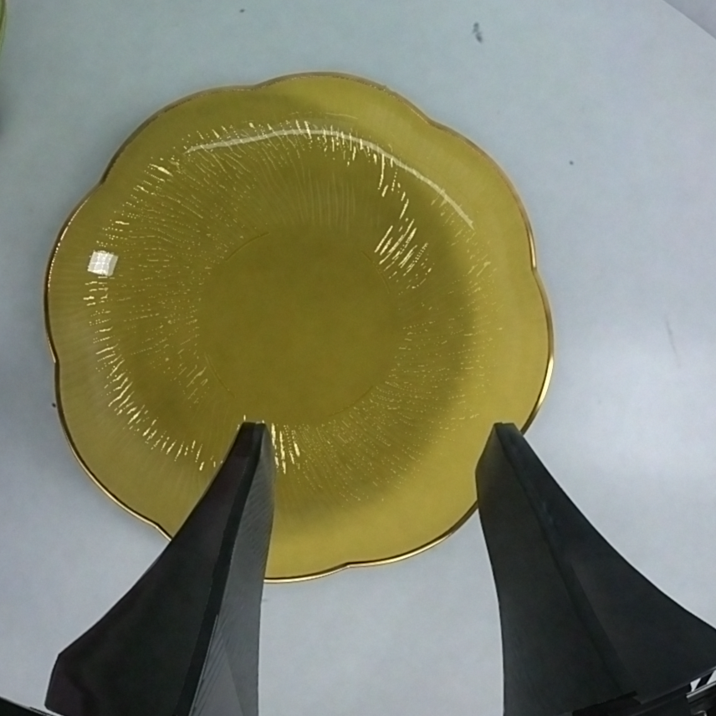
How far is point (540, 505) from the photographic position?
3.10 inches

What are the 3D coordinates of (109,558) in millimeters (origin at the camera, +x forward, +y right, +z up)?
(220, -143, -121)

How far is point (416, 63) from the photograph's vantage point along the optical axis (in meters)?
0.240

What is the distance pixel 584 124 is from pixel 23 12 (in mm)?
439

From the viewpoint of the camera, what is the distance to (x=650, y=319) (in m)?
0.253

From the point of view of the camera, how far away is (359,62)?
9.29 inches

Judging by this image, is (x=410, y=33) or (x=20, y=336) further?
(x=410, y=33)

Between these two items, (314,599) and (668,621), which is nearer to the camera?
(668,621)

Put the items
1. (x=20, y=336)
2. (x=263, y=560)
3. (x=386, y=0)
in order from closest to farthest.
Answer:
(x=263, y=560) → (x=20, y=336) → (x=386, y=0)

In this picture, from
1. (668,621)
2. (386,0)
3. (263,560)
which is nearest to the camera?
(668,621)

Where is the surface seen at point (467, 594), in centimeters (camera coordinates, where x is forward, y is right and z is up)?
(24.0, 6.5, -14.2)

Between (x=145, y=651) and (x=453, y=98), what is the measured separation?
29.2cm

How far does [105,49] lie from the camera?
0.720 ft

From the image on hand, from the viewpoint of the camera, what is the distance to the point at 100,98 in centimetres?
22.0

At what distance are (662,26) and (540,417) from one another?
1.225 ft

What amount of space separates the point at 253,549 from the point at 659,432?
279mm

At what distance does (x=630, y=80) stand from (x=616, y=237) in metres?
0.140

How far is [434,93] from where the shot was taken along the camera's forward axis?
24.0 cm

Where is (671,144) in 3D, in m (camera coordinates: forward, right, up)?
(0.259, 0.242, 0.156)

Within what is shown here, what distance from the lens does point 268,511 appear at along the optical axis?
100mm

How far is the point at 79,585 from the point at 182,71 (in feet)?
1.070

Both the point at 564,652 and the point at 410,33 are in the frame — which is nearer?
the point at 564,652

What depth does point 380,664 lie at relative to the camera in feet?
0.771
